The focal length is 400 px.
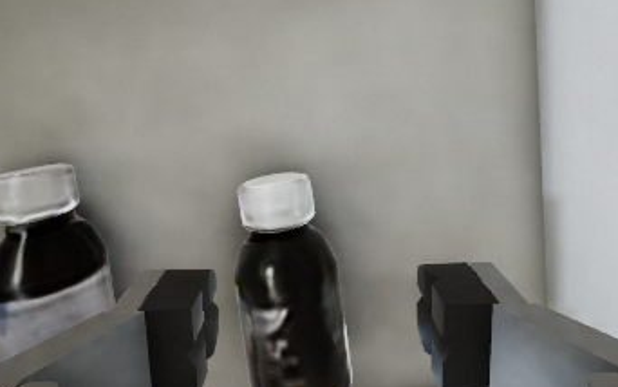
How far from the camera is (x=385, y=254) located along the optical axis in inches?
8.05

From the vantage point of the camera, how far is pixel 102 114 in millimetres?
182

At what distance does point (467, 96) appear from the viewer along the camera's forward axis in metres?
0.18

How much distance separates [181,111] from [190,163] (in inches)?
0.99

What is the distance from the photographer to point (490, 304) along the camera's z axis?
7.4 cm

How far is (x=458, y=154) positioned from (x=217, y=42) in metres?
0.12

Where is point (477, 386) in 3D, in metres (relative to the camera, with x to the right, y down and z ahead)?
(0.030, 0.032, 0.079)

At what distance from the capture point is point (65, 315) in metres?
0.17

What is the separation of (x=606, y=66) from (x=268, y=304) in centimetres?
15.1

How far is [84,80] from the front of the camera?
177 millimetres

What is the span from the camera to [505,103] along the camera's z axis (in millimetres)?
181

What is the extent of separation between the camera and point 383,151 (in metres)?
0.19

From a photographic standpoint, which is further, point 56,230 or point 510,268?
point 510,268

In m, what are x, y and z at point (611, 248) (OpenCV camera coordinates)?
(0.111, 0.017, 0.156)

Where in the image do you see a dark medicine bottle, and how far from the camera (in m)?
(275, 283), 0.166 m

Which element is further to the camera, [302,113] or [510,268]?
[510,268]

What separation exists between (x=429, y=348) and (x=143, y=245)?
6.10 inches
